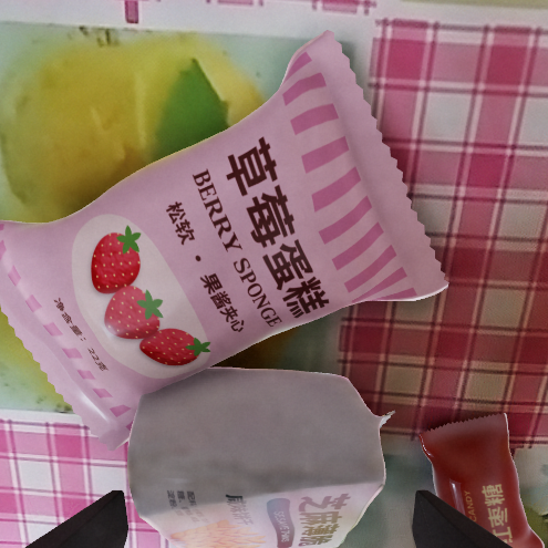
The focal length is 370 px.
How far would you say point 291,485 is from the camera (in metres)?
0.07

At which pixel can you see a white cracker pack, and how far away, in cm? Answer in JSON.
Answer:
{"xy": [224, 445], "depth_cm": 7.5}

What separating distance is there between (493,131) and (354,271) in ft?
0.21

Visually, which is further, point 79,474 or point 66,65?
point 79,474

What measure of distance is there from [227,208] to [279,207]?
1.0 centimetres

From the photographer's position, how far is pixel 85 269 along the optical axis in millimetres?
75

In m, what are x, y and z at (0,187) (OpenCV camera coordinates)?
(-0.080, -0.025, 0.110)

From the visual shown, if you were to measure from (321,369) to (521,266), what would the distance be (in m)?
0.07

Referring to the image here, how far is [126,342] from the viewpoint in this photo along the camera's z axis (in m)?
0.08

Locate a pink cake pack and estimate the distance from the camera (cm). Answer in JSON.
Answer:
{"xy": [171, 270], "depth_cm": 7.4}

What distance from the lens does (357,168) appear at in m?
0.09

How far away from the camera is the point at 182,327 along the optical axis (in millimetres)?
77

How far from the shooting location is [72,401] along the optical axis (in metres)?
0.10

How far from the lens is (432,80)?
0.11 meters

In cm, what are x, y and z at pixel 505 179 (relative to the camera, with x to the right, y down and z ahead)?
(6.7, -2.7, 11.0)

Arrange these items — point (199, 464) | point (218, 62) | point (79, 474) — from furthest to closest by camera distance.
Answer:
point (79, 474), point (218, 62), point (199, 464)

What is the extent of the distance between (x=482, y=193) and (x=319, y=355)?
6.9 cm

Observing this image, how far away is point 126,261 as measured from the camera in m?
0.07

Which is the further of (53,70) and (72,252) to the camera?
(53,70)
